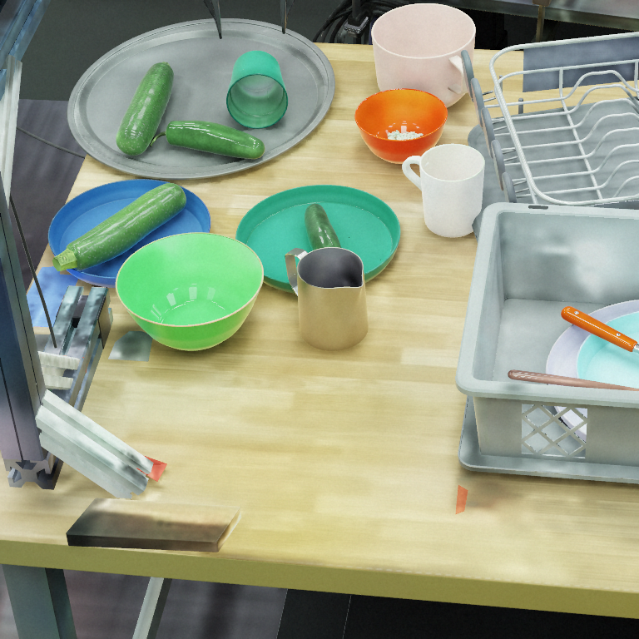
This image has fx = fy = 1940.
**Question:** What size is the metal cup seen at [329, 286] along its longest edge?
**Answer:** Physically, the metal cup seen at [329, 286] is about 0.1 m in length.

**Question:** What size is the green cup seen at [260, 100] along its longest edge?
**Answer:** Physically, the green cup seen at [260, 100] is about 0.1 m in length.

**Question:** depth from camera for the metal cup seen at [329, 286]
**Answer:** In camera coordinates, the metal cup seen at [329, 286] has a depth of 2.1 m.

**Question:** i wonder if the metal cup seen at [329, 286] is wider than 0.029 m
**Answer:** Yep

